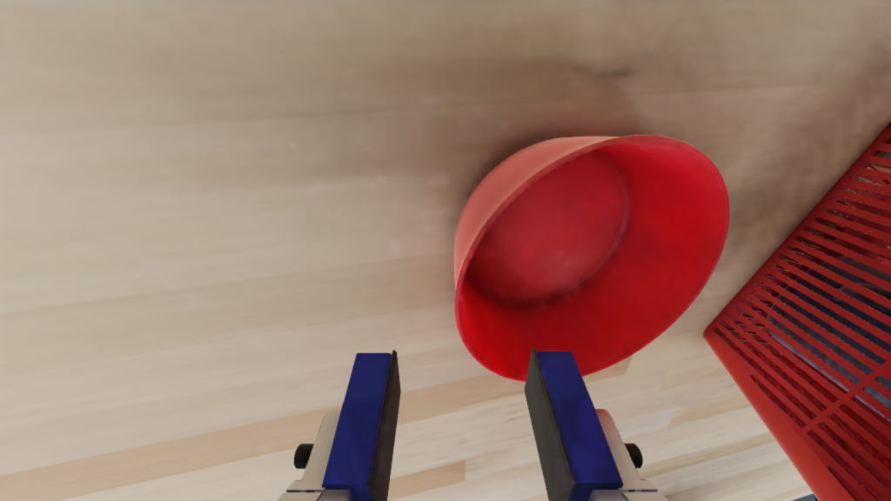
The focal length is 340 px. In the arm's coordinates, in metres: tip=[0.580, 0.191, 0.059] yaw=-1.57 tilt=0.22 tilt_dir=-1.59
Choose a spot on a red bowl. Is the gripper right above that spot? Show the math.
Red bowl: pixel (599, 243)
Where the gripper would land: (422, 247)
Gap right in the picture ≈ 0.097 m
Gap up in the picture ≈ -0.009 m
Picture right, in the arm's axes = (cos(yaw), sin(yaw)) = (cos(-1.57), sin(-1.57)) = (0.001, -1.000)
Picture up, in the arm's axes = (-sin(yaw), cos(yaw)) = (1.000, 0.001)
Move = gap right × picture right + gap up × picture up = 0.097 × (0.001, -1.000) + (-0.009) × (1.000, 0.001) = (-0.009, -0.097) m
Goal = tip + move = (0.580, 0.191) + (-0.009, -0.097) = (0.571, 0.094) m
Length of the move = √((-0.009)² + (-0.097)²) = 0.097 m
Lined up (within 0.02 m)? 0.097 ≥ 0.02, so no
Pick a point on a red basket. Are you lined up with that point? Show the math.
Red basket: pixel (836, 427)
Where the gripper would land: (422, 247)
Gap right in the picture ≈ 0.199 m
Gap up in the picture ≈ -0.084 m
Picture right, in the arm's axes = (cos(yaw), sin(yaw)) = (cos(-1.57), sin(-1.57)) = (0.001, -1.000)
Picture up, in the arm's axes = (-sin(yaw), cos(yaw)) = (1.000, 0.001)
Move = gap right × picture right + gap up × picture up = 0.199 × (0.001, -1.000) + (-0.084) × (1.000, 0.001) = (-0.084, -0.199) m
Goal = tip + move = (0.580, 0.191) + (-0.084, -0.199) = (0.496, -0.008) m
Length of the move = √((-0.084)² + (-0.199)²) = 0.216 m
Lined up (within 0.02 m)? 0.216 ≥ 0.02, so no
